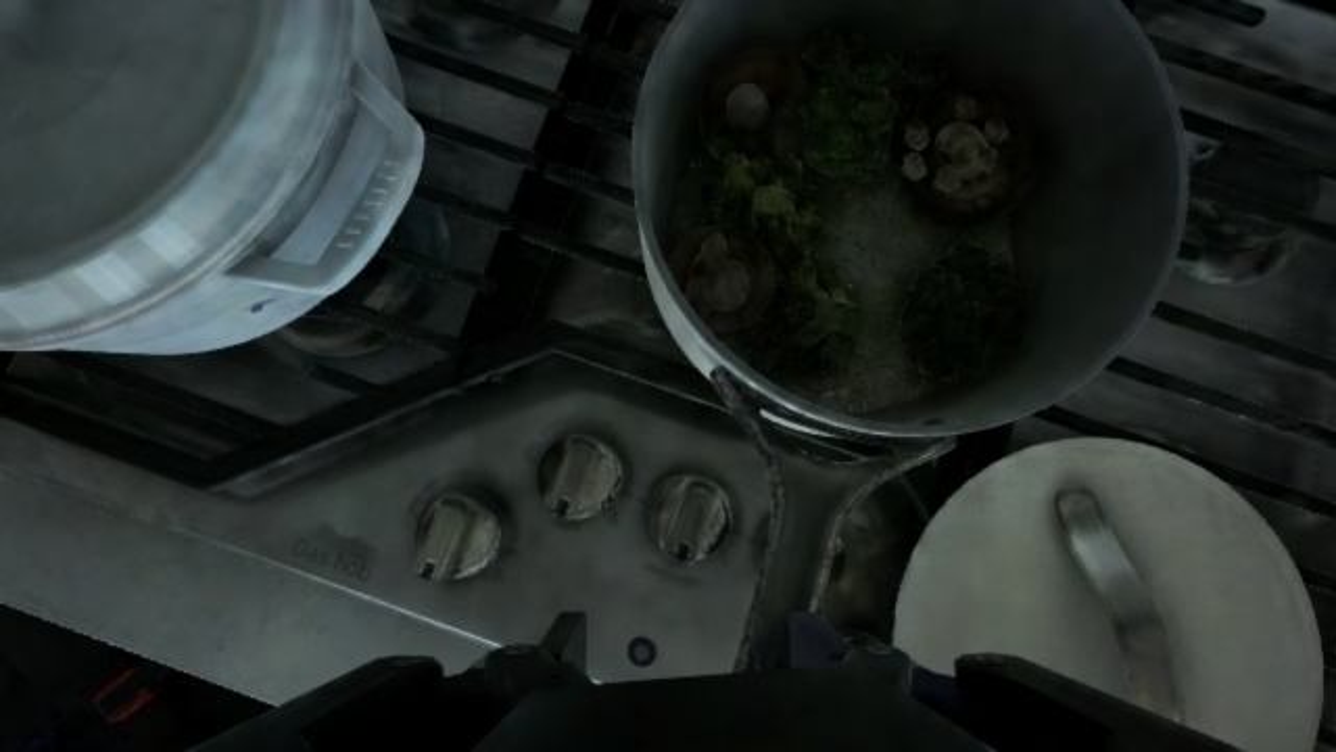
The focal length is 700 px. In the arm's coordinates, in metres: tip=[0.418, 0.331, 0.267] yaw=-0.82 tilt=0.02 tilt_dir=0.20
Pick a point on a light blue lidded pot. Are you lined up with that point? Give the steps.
Light blue lidded pot: pixel (351, 220)
Going straight down, the gripper lands at: (673, 556)
Gap right in the image ~ -0.118 m
Gap up in the image ~ 0.136 m
Image right, in the arm's axes = (cos(yaw), sin(yaw)) = (cos(-0.82), sin(-0.82)) = (0.682, -0.731)
Image up, in the arm's axes = (-sin(yaw), cos(yaw)) = (0.731, 0.682)
Move = gap right * image right + gap up * image up = -0.118 * (0.682, -0.731) + 0.136 * (0.731, 0.682) = (0.019, 0.179) m
Goal = tip + move = (0.418, 0.331) + (0.019, 0.179) = (0.437, 0.510) m
Length of the move = sqrt(0.019**2 + 0.179**2) = 0.180 m
Lined up (within 0.02 m)? 0.180 >= 0.02, so no
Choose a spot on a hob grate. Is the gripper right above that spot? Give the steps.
Hob grate: pixel (410, 397)
Going straight down, the gripper lands at: (673, 556)
Gap right in the image ~ -0.132 m
Gap up in the image ~ 0.080 m
Image right, in the arm's axes = (cos(yaw), sin(yaw)) = (cos(-0.82), sin(-0.82)) = (0.682, -0.731)
Image up, in the arm's axes = (-sin(yaw), cos(yaw)) = (0.731, 0.682)
Move = gap right * image right + gap up * image up = -0.132 * (0.682, -0.731) + 0.080 * (0.731, 0.682) = (-0.032, 0.151) m
Goal = tip + move = (0.418, 0.331) + (-0.032, 0.151) = (0.386, 0.482) m
Length of the move = sqrt((-0.032)**2 + 0.151**2) = 0.154 m
Lined up (within 0.02 m)? 0.154 >= 0.02, so no
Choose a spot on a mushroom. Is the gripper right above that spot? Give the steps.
Mushroom: pixel (965, 128)
Going straight down, the gripper lands at: (673, 556)
Gap right in the image ~ 0.130 m
Gap up in the image ~ 0.195 m
Image right, in the arm's axes = (cos(yaw), sin(yaw)) = (cos(-0.82), sin(-0.82)) = (0.682, -0.731)
Image up, in the arm's axes = (-sin(yaw), cos(yaw)) = (0.731, 0.682)
Move = gap right * image right + gap up * image up = 0.130 * (0.682, -0.731) + 0.195 * (0.731, 0.682) = (0.231, 0.038) m
Goal = tip + move = (0.418, 0.331) + (0.231, 0.038) = (0.649, 0.369) m
Length of the move = sqrt(0.231**2 + 0.038**2) = 0.234 m
Lined up (within 0.02 m)? 0.234 >= 0.02, so no
